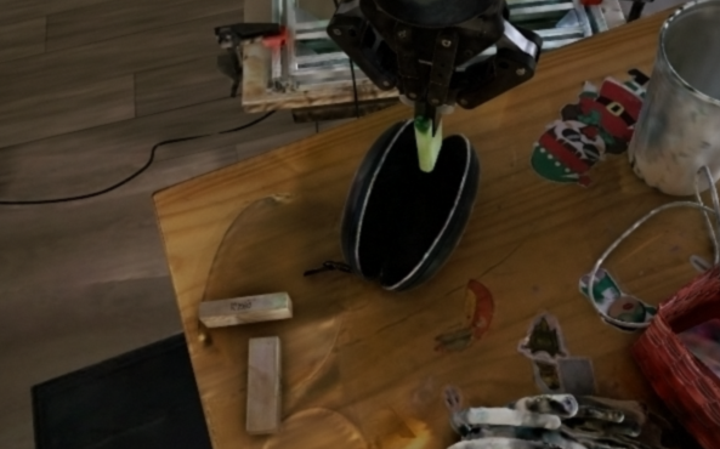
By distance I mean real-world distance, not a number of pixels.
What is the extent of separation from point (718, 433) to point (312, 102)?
701 mm

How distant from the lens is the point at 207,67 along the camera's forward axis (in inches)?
76.39

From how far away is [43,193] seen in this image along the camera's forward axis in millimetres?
1766

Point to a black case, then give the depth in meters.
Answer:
(393, 239), 0.547 meters

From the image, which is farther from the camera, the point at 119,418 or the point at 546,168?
the point at 119,418

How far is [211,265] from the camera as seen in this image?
0.56 metres

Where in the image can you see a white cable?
(710, 181)

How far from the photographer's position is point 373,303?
1.737ft

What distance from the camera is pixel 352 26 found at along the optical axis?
36.1 cm

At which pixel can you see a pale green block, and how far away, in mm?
(431,153), 450 mm

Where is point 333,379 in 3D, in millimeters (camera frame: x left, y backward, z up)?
(22, -502, -127)

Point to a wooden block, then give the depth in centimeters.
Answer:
(278,300), 51.2 centimeters

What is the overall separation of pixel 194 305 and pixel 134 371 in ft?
2.01

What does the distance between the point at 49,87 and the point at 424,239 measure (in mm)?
1817

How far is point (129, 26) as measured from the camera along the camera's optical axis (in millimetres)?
2060

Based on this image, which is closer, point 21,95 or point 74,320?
point 74,320

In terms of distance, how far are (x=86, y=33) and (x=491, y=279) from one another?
197.4cm

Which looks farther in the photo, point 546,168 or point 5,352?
point 5,352

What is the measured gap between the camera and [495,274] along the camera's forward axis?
1.746 feet

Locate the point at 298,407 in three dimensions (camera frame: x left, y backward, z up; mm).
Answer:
(50, -493, -148)

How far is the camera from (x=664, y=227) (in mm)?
539
